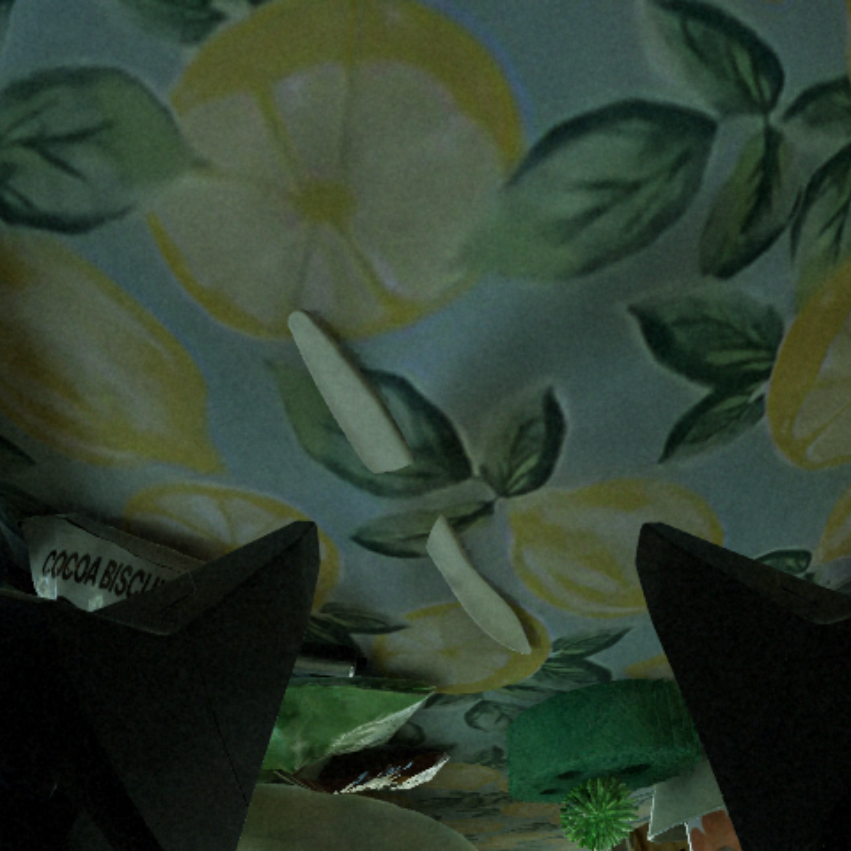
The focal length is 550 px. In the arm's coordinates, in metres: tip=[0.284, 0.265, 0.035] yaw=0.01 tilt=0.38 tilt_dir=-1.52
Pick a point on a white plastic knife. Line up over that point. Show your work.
White plastic knife: pixel (385, 445)
Spot straight below the gripper: (473, 443)
Error right in the picture ≈ -0.021 m
Error up in the picture ≈ 0.000 m
Picture right, in the arm's axes = (cos(yaw), sin(yaw)) = (cos(0.01), sin(0.01)) = (1.000, 0.010)
Picture up, in the arm's axes = (-sin(yaw), cos(yaw)) = (-0.010, 1.000)
Move = error right * picture right + error up * picture up = -0.021 * (1.000, 0.010) + 0.000 * (-0.010, 1.000) = (-0.021, 0.000) m
New position = tip + move = (0.284, 0.265) + (-0.021, 0.000) = (0.263, 0.265) m
Length of the move = sqrt((-0.021)^2 + 0.000^2) = 0.021 m
Lined up already (within 0.02 m)? 0.021 >= 0.02, so no
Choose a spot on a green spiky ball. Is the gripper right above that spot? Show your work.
Green spiky ball: pixel (591, 818)
Spot straight below the gripper: (473, 443)
Error right in the picture ≈ 0.061 m
Error up in the picture ≈ -0.182 m
Picture right, in the arm's axes = (cos(yaw), sin(yaw)) = (cos(0.01), sin(0.01)) = (1.000, 0.010)
Picture up, in the arm's axes = (-sin(yaw), cos(yaw)) = (-0.010, 1.000)
Move = error right * picture right + error up * picture up = 0.061 * (1.000, 0.010) + (-0.182) * (-0.010, 1.000) = (0.063, -0.181) m
New position = tip + move = (0.284, 0.265) + (0.063, -0.181) = (0.347, 0.084) m
Length of the move = sqrt(0.063^2 + (-0.181)^2) = 0.192 m
Lined up (within 0.02 m)? 0.192 >= 0.02, so no
